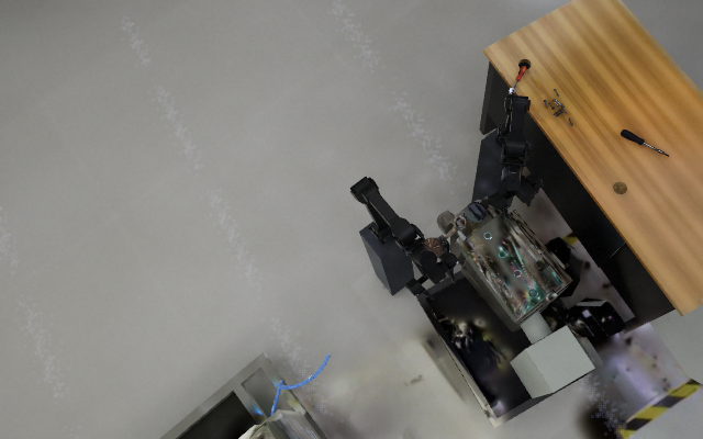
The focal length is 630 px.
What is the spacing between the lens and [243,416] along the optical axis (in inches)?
115.87

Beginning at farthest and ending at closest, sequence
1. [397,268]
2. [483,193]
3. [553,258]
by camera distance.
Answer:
[483,193]
[397,268]
[553,258]

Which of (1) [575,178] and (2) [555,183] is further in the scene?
(2) [555,183]

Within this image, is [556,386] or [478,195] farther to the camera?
[478,195]

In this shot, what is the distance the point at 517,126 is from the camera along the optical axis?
200.9 cm

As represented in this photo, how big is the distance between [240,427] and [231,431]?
4.5 cm

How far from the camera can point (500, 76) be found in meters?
2.720

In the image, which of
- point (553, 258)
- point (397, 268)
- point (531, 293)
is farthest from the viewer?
point (397, 268)

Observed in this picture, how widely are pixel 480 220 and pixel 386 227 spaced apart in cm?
34.5

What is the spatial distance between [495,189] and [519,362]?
29.52 inches

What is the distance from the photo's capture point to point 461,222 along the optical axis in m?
2.237

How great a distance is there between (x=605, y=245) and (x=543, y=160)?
0.450 metres

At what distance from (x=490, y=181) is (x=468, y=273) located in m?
0.439

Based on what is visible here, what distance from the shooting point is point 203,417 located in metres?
2.965

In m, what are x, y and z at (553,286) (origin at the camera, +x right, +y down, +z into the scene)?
(0.677, 0.227, 2.118)

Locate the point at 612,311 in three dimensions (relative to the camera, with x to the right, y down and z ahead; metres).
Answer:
(1.108, 0.390, 2.680)

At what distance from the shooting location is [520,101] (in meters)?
2.064

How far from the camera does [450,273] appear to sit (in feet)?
6.815

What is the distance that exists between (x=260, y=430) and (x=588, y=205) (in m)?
1.553

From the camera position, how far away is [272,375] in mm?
2945

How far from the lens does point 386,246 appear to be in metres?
2.465

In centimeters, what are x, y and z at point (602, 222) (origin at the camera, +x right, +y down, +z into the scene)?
(100.4, 1.1, 252.3)

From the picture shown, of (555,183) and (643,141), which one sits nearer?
(643,141)
